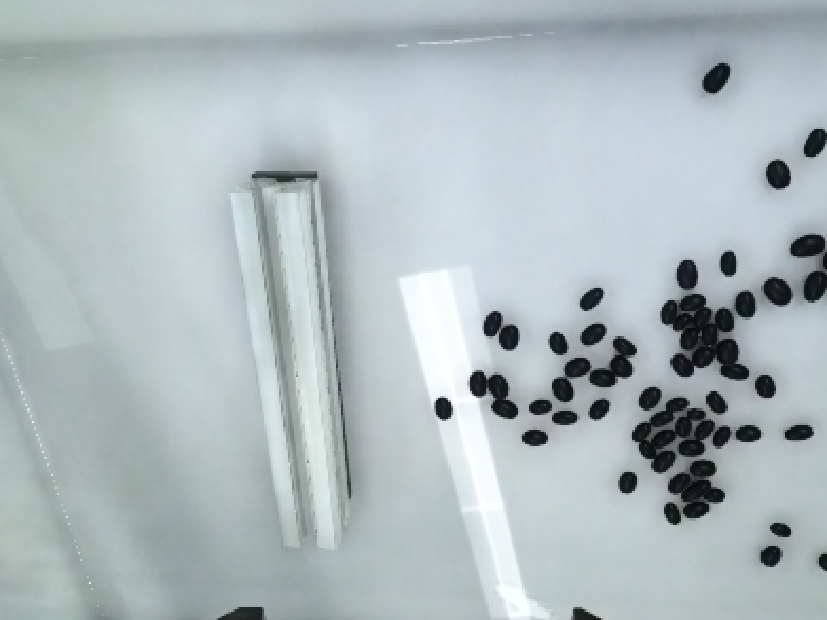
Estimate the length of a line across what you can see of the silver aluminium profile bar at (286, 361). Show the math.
Physical size ≈ 2.6 cm
Edges: (254, 365), (336, 356)
Size in the image = √((336 - 254)² + (365 - 356)²) = 82 px
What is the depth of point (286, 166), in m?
0.19
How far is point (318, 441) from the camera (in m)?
0.20
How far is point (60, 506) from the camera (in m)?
0.26
